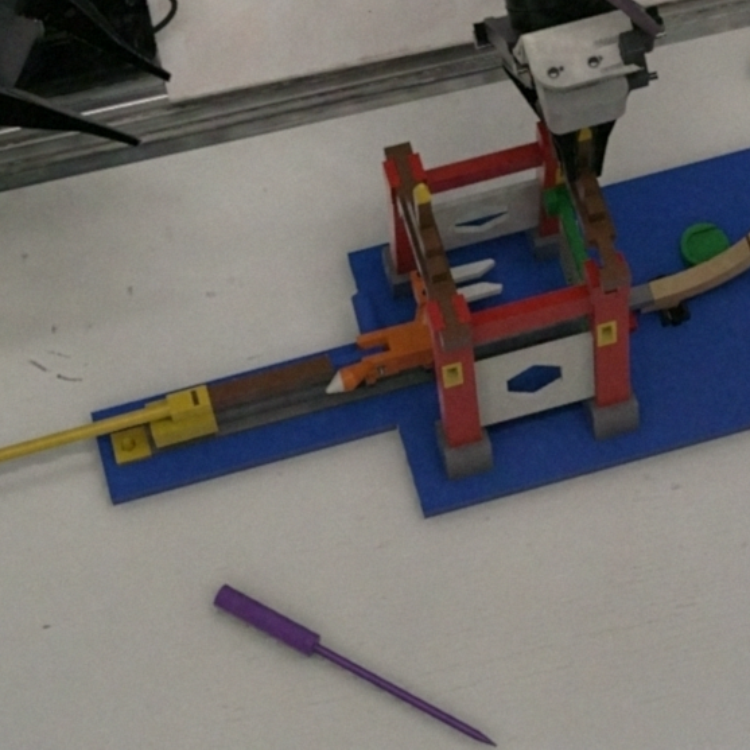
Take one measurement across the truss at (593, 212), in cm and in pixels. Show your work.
Actual size ~ 7.3 cm
Edge pixels: (579, 160), (615, 288)
Size in the image = sqrt((615 - 579)**2 + (288 - 160)**2) = 133 px
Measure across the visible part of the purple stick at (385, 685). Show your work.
Actual size ~ 18.8 cm
Edge pixels: (216, 593), (496, 745)
Size in the image = sqrt((496 - 216)**2 + (745 - 593)**2) = 319 px
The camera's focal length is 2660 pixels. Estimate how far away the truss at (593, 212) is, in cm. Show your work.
Distance from the camera = focal length * actual size / size in the image = 2660 * 7.3 / 133 = 146.0 cm
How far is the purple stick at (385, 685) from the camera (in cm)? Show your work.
Distance from the camera = focal length * actual size / size in the image = 2660 * 18.8 / 319 = 156.8 cm
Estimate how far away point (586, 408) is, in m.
1.612
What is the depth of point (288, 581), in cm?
158.9
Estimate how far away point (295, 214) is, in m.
1.708
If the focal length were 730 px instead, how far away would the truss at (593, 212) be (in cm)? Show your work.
Distance from the camera = focal length * actual size / size in the image = 730 * 7.3 / 133 = 40.1 cm
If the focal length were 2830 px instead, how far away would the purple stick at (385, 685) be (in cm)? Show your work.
Distance from the camera = focal length * actual size / size in the image = 2830 * 18.8 / 319 = 166.8 cm
